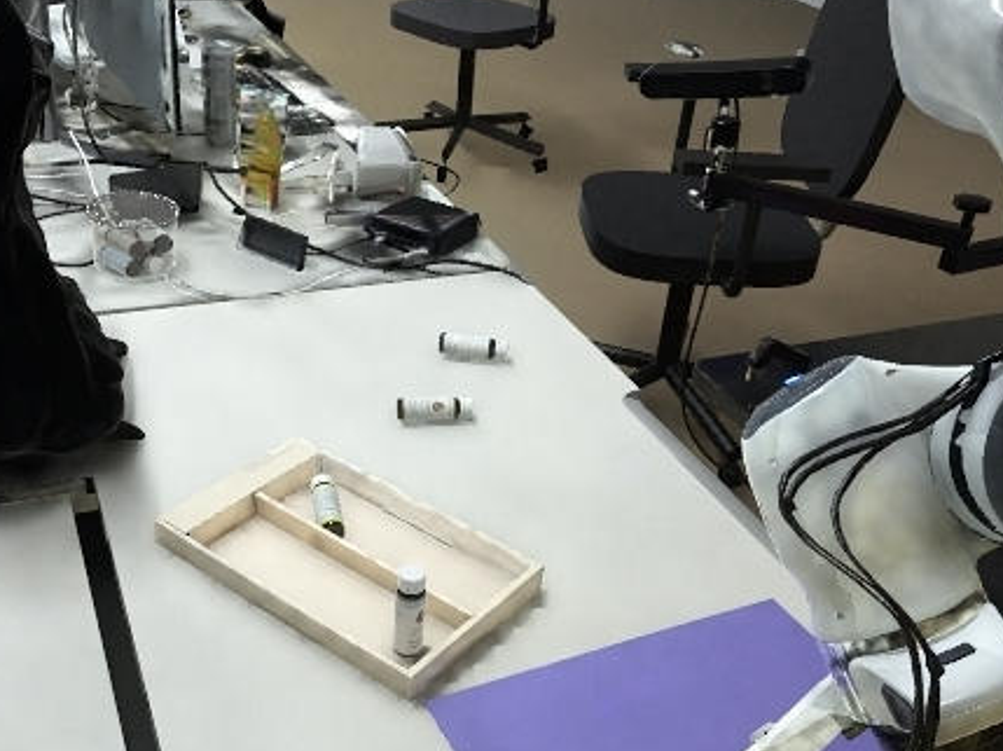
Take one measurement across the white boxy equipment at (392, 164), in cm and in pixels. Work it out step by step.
True span ~ 9.8 cm
Edge pixels: (355, 164), (423, 164)
Apparent span = 423 - 355 = 68 px
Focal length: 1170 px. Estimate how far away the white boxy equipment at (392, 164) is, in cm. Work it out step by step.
Distance from the camera = focal length * true span / apparent span = 1170 * 9.8 / 68 = 168.6 cm
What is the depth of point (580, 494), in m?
1.117
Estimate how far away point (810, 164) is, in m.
2.046
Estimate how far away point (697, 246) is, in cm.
226.5
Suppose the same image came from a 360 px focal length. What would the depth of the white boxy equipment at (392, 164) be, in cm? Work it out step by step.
Distance from the camera = focal length * true span / apparent span = 360 * 9.8 / 68 = 51.9 cm
